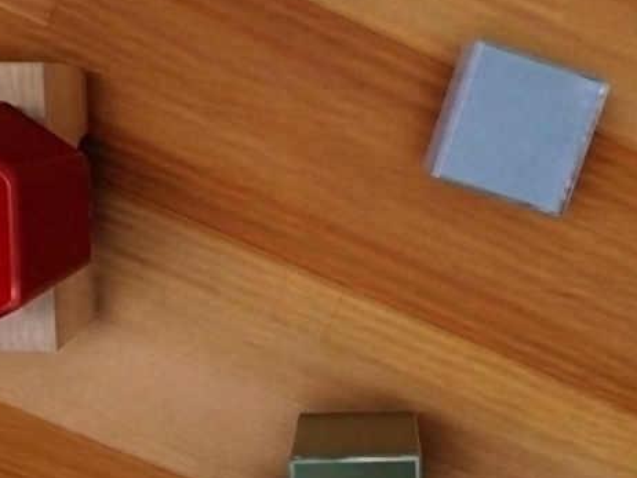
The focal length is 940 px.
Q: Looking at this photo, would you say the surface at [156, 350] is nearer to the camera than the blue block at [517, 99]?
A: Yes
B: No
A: B
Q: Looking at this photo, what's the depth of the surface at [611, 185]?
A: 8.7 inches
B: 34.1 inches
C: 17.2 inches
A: A
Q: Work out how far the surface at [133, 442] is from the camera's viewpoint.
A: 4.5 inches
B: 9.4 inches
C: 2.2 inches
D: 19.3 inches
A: B
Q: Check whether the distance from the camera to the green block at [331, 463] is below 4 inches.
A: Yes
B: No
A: B
